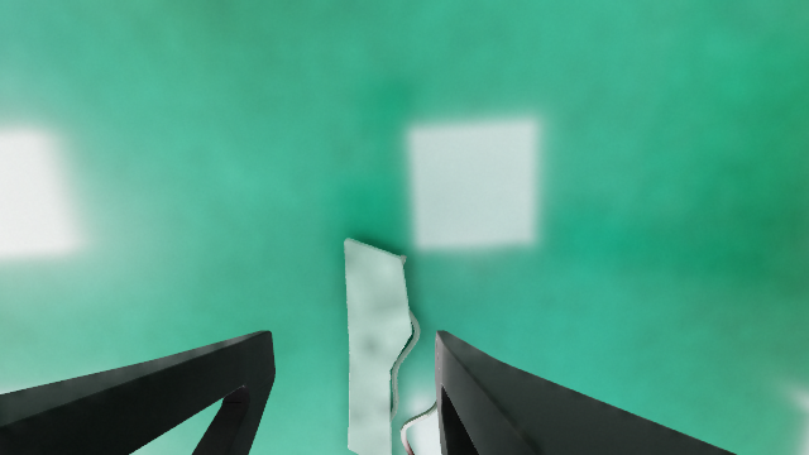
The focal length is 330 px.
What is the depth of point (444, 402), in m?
0.075
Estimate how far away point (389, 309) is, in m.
0.138
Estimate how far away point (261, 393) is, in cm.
8.1
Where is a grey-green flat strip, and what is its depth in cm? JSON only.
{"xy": [378, 274], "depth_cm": 13.5}
